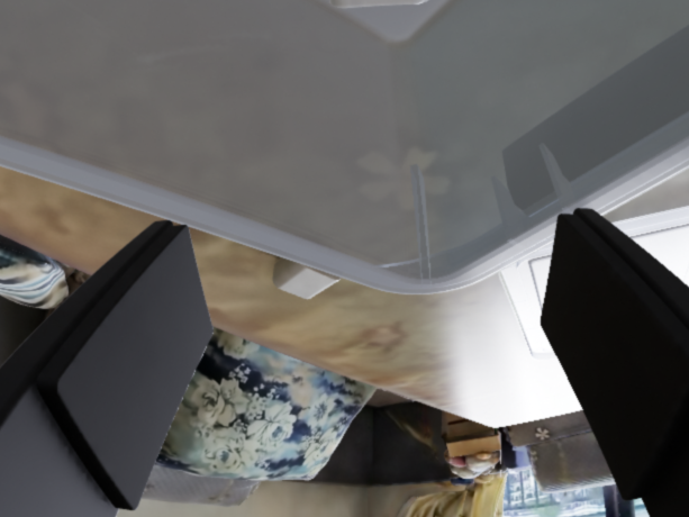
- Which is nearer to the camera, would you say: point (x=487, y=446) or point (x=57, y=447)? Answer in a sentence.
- Point (x=57, y=447) is closer.
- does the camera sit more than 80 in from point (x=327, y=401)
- No.
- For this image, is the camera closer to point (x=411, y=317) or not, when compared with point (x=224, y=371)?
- Yes.
